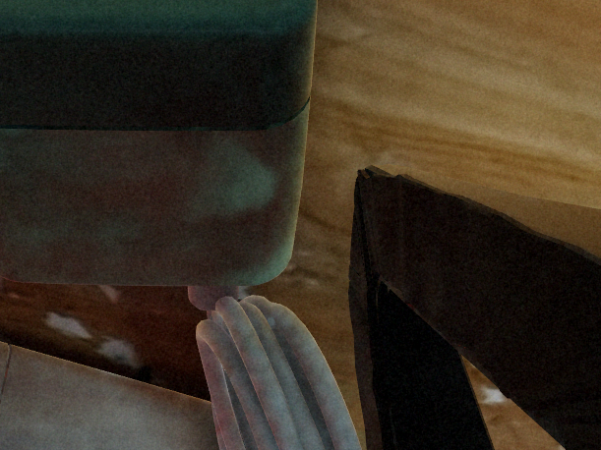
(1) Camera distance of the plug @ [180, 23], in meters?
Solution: approximately 0.083 m
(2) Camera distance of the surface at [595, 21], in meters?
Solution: approximately 0.119 m
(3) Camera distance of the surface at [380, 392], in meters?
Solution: approximately 0.084 m
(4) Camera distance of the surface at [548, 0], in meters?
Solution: approximately 0.117 m
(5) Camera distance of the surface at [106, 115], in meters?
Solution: approximately 0.091 m
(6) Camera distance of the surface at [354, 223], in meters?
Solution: approximately 0.098 m
